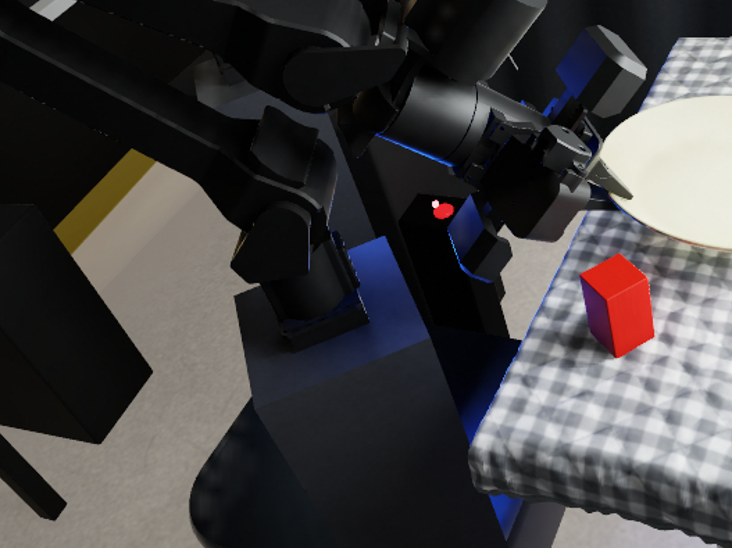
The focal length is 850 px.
(1) Between the red block near (616, 310) and the cream plate near (697, 151), how far is it?
Solution: 20.9 centimeters
(2) Between point (550, 407) and point (474, 229), how far is it?
Solution: 13.8 centimeters
(3) Between point (321, 275) and point (389, 25), how far is it?
Solution: 20.3 centimeters
(4) Between point (641, 471) and point (484, 50), how far is it?
Solution: 26.5 centimeters
(5) How far into the scene is the cream plate near (697, 151), counting from the camera?
Solution: 66.8 centimeters
(6) depth of point (641, 471)
Solution: 49.9 centimeters
(7) Depth of the red block near (616, 310) from the viewer?
Solution: 53.5 centimeters
(8) Looking at this photo, what's the depth of point (550, 407)?
Solution: 55.2 centimeters
